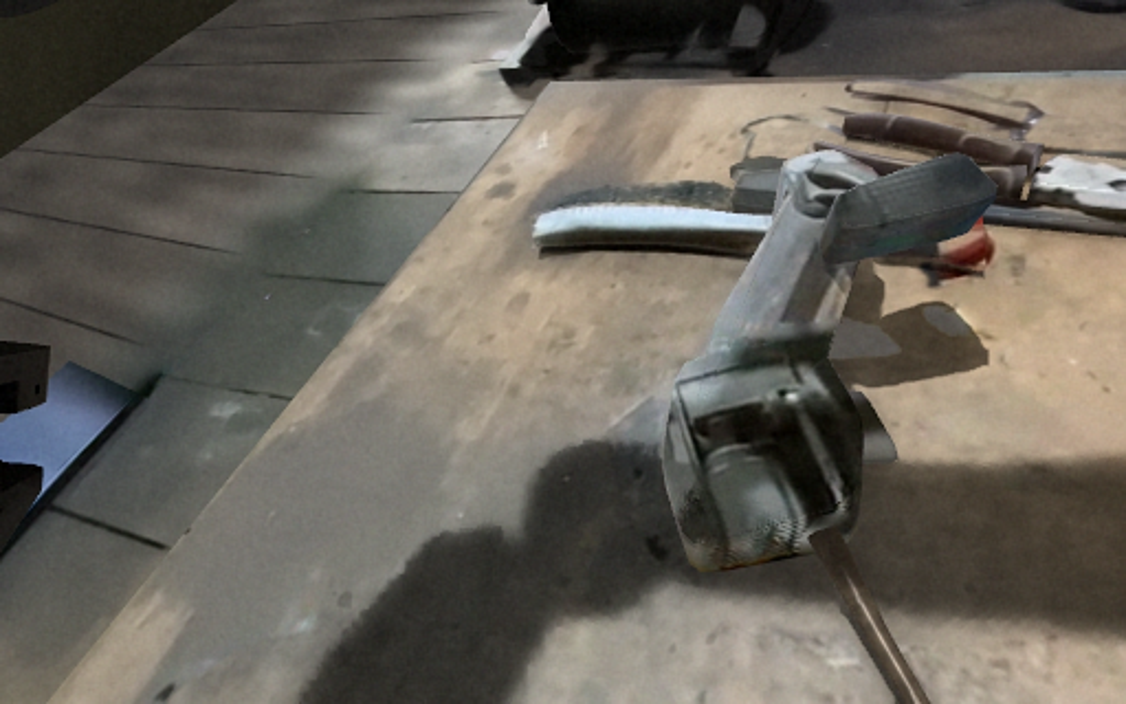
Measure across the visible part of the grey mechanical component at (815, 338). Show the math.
Actual size ≈ 17.2 cm
Edges: (727, 571), (878, 176)
Size in pixels = √((878 − 727)² + (571 − 176)²) = 423 px
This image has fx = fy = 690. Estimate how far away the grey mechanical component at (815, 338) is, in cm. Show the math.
Distance = focal length × actual size / size in pixels = 690 × 17.2 / 423 = 28.1 cm
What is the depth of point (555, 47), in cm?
118.5
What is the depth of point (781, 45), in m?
0.99
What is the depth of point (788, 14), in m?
1.05
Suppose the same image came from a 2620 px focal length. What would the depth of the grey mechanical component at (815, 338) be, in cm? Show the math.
Distance = focal length × actual size / size in pixels = 2620 × 17.2 / 423 = 106.5 cm
